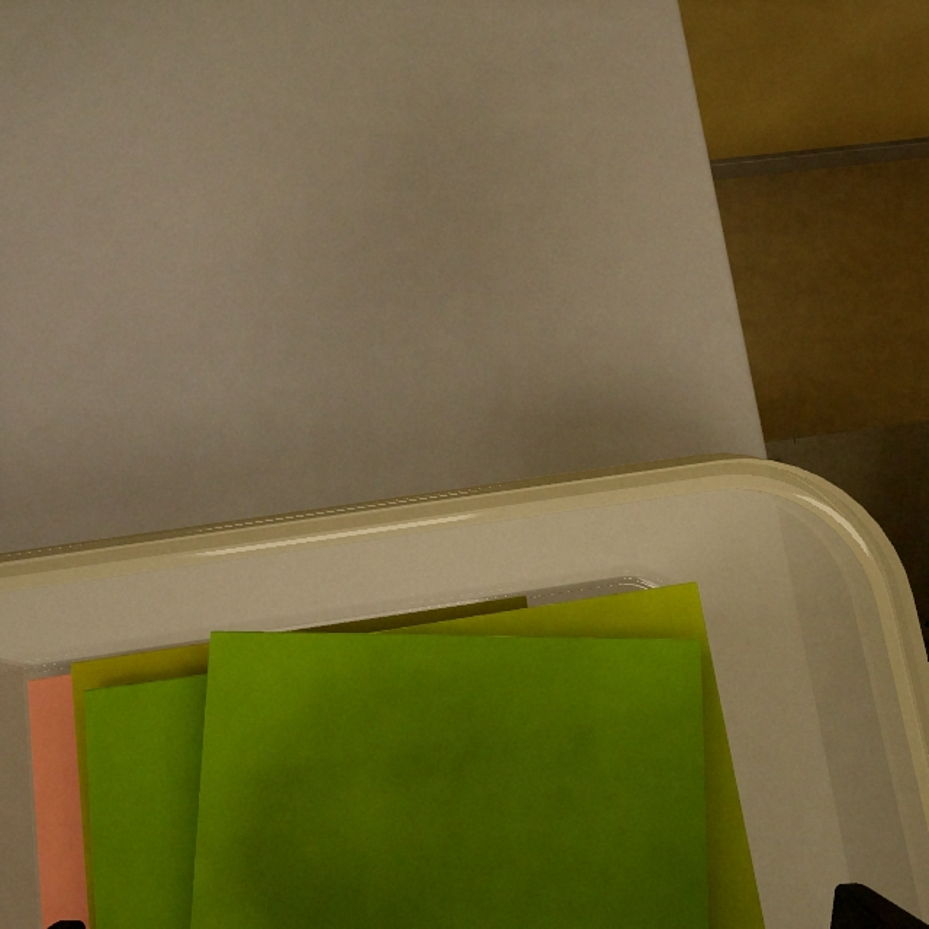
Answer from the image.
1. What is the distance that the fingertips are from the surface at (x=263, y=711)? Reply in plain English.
Approximately 0.045 m.
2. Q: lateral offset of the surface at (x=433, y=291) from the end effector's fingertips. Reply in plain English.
0.005 m to the left, roughly.
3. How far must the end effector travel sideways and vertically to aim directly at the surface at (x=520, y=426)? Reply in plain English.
Approximately 0.011 m to the right and 0.045 m up.
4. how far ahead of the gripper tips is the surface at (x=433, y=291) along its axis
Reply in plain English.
About 0.086 m along the axis.
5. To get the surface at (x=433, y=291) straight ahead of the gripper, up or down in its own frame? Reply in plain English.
For pointing at the surface at (x=433, y=291), the required vertical shift in the end effector's frame is up.
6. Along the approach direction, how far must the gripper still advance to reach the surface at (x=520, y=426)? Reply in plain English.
The surface at (x=520, y=426): 0.075 m.
